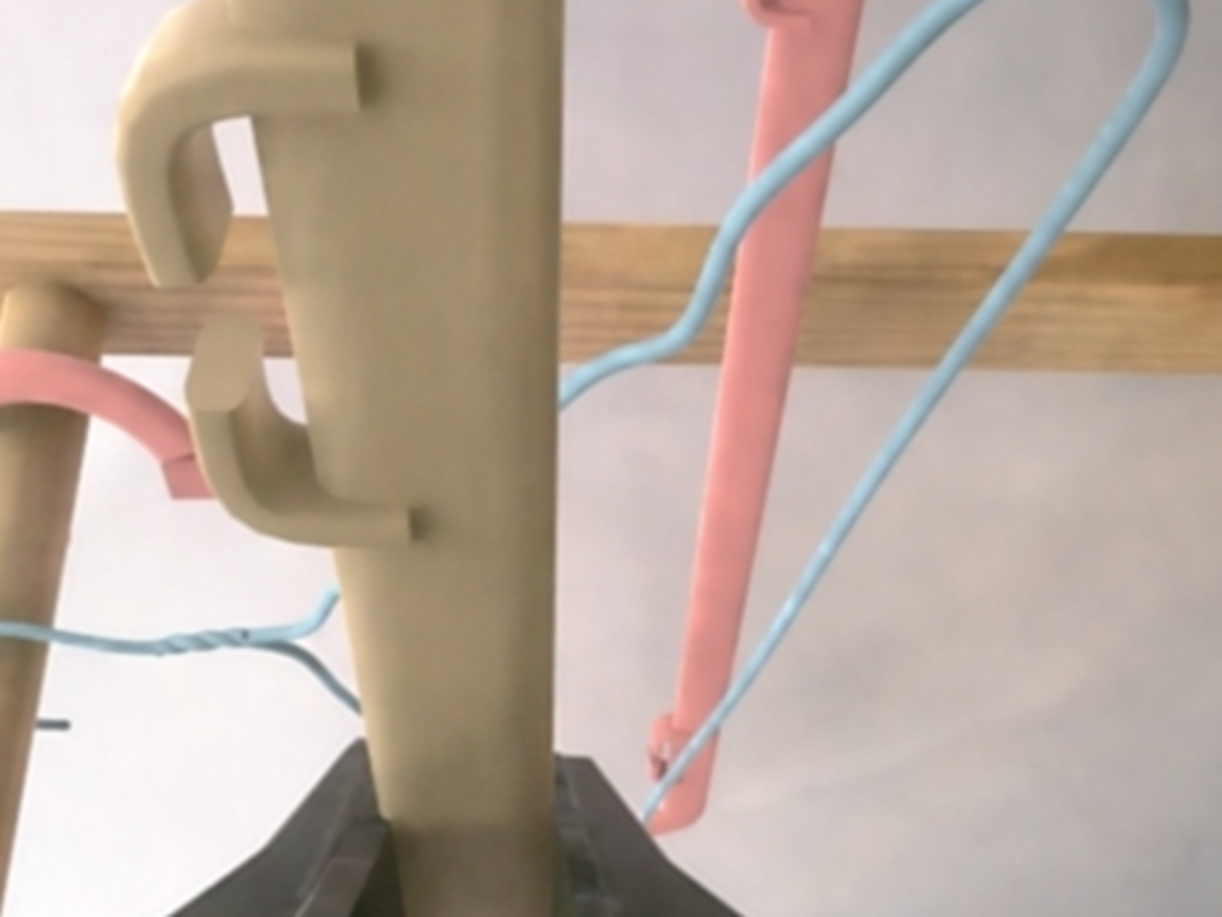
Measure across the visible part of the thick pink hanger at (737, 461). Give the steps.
Physical span ~ 1.7 cm
Opposite edges: (711, 456), (772, 468)
Span in the image = sqrt((772 - 711)**2 + (468 - 456)**2) = 62 px
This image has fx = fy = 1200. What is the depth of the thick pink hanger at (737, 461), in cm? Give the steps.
Distance from the camera = focal length * physical span / span in the image = 1200 * 1.7 / 62 = 32.9 cm
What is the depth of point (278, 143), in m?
0.064
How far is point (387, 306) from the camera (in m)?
0.071
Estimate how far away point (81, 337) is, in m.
0.333
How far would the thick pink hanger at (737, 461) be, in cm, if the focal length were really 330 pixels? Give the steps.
Distance from the camera = focal length * physical span / span in the image = 330 * 1.7 / 62 = 9.0 cm
